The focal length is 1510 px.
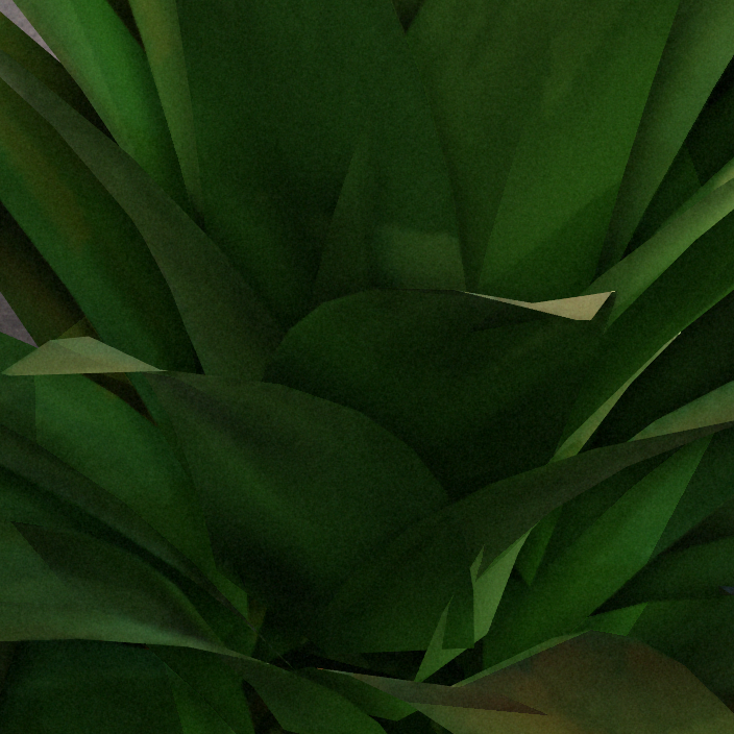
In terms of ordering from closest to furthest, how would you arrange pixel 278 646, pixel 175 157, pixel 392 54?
1. pixel 392 54
2. pixel 175 157
3. pixel 278 646

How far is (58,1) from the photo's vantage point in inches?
3.13

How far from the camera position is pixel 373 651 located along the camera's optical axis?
9.5cm

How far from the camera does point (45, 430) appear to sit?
0.297 ft

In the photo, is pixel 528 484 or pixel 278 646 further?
pixel 278 646

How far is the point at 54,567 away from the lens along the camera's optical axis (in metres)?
0.082

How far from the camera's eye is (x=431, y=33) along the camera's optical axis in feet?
0.212

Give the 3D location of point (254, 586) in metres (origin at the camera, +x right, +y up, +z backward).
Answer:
(-0.007, -0.014, -0.096)

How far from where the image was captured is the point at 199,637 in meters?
0.091

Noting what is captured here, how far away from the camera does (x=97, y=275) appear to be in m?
0.091

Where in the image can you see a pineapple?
(396,505)

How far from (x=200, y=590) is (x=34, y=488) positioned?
13 millimetres

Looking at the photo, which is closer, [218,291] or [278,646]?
[218,291]

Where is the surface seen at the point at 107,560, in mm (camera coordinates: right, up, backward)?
(-15, -11, -89)

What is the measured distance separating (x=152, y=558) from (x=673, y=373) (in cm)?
3.7

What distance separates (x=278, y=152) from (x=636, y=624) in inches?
1.51

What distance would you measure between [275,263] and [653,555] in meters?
0.029

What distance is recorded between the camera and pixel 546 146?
0.235 ft
